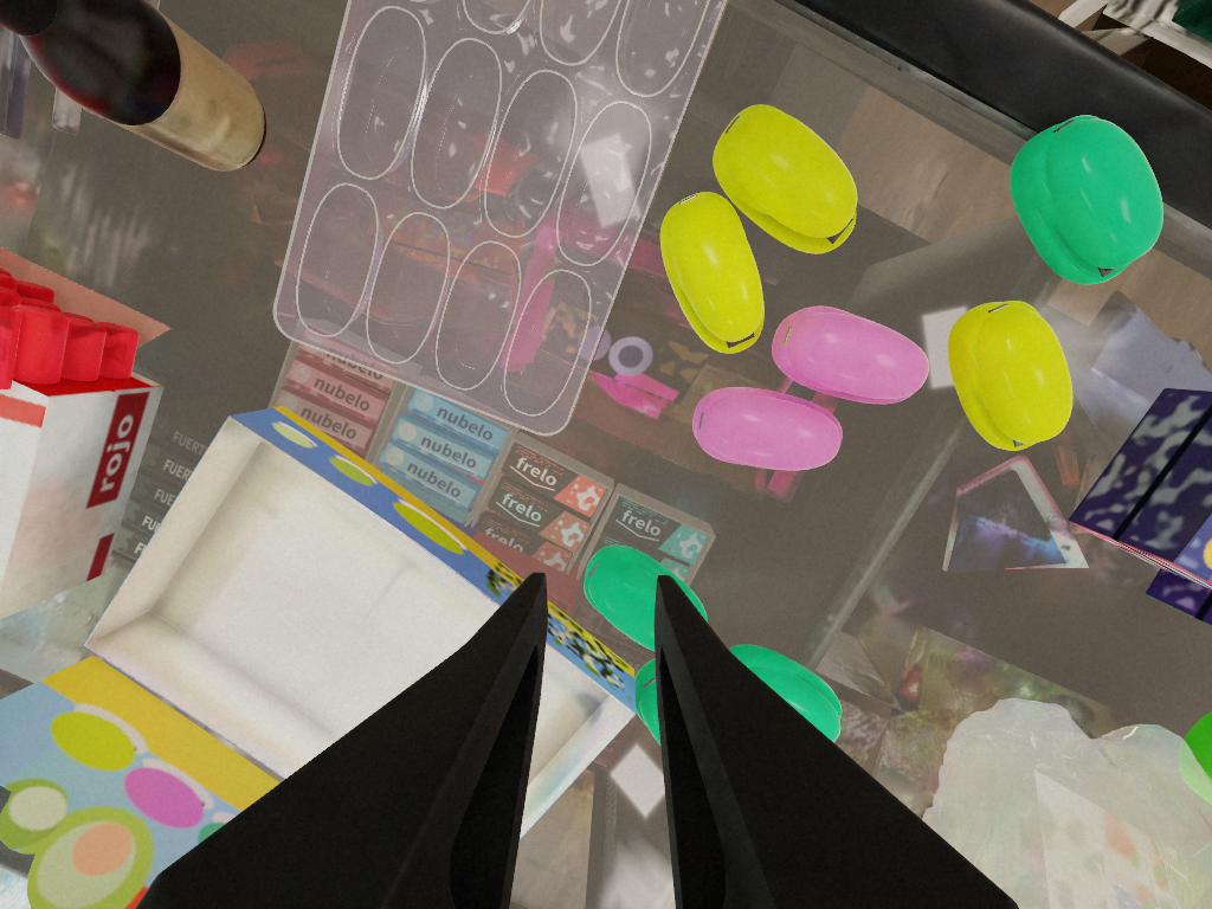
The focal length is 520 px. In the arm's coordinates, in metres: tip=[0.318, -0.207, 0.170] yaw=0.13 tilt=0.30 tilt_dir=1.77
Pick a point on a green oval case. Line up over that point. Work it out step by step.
Green oval case: at (1114, 213)
Spot straight below the gripper: (612, 474)
Error right in the image ≈ 0.166 m
Error up in the image ≈ 0.100 m
Image right, in the arm's axes = (cos(yaw), sin(yaw)) = (cos(0.13), sin(0.13)) = (0.992, 0.130)
Image up, in the arm's axes = (-sin(yaw), cos(yaw)) = (-0.130, 0.992)
Move = error right × image right + error up × image up = 0.166 × (0.992, 0.130) + 0.100 × (-0.130, 0.992) = (0.152, 0.121) m
New position = tip + move = (0.318, -0.207) + (0.152, 0.121) = (0.470, -0.086) m
Length of the move = √(0.152² + 0.121²) = 0.194 m
Lined up before moving (within 0.02 m)? 0.194 ≥ 0.02, so no
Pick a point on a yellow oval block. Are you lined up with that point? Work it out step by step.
Yellow oval block: at (726, 269)
Spot straight below the gripper: (612, 474)
Error right in the image ≈ 0.039 m
Error up in the image ≈ 0.081 m
Image right, in the arm's axes = (cos(yaw), sin(yaw)) = (cos(0.13), sin(0.13)) = (0.992, 0.130)
Image up, in the arm's axes = (-sin(yaw), cos(yaw)) = (-0.130, 0.992)
Move = error right × image right + error up × image up = 0.039 × (0.992, 0.130) + 0.081 × (-0.130, 0.992) = (0.028, 0.085) m
New position = tip + move = (0.318, -0.207) + (0.028, 0.085) = (0.346, -0.122) m
Length of the move = √(0.028² + 0.085²) = 0.089 m
Lined up (within 0.02 m)? 0.089 ≥ 0.02, so no
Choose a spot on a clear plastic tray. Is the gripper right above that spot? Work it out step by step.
Clear plastic tray: at (528, 140)
Spot straight below the gripper: (612, 474)
Error right in the image ≈ -0.035 m
Error up in the image ≈ 0.132 m
Image right, in the arm's axes = (cos(yaw), sin(yaw)) = (cos(0.13), sin(0.13)) = (0.992, 0.130)
Image up, in the arm's axes = (-sin(yaw), cos(yaw)) = (-0.130, 0.992)
Move = error right × image right + error up × image up = -0.035 × (0.992, 0.130) + 0.132 × (-0.130, 0.992) = (-0.052, 0.126) m
New position = tip + move = (0.318, -0.207) + (-0.052, 0.126) = (0.266, -0.081) m
Length of the move = √((-0.052)² + 0.126²) = 0.136 m
Lined up (within 0.02 m)? 0.136 ≥ 0.02, so no
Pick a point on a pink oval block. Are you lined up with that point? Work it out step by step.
Pink oval block: at (777, 434)
Spot straight below the gripper: (612, 474)
Error right in the image ≈ 0.061 m
Error up in the image ≈ 0.023 m
Image right, in the arm's axes = (cos(yaw), sin(yaw)) = (cos(0.13), sin(0.13)) = (0.992, 0.130)
Image up, in the arm's axes = (-sin(yaw), cos(yaw)) = (-0.130, 0.992)
Move = error right × image right + error up × image up = 0.061 × (0.992, 0.130) + 0.023 × (-0.130, 0.992) = (0.058, 0.031) m
New position = tip + move = (0.318, -0.207) + (0.058, 0.031) = (0.376, -0.176) m
Length of the move = √(0.058² + 0.031²) = 0.066 m
Lined up (within 0.02 m)? 0.066 ≥ 0.02, so no
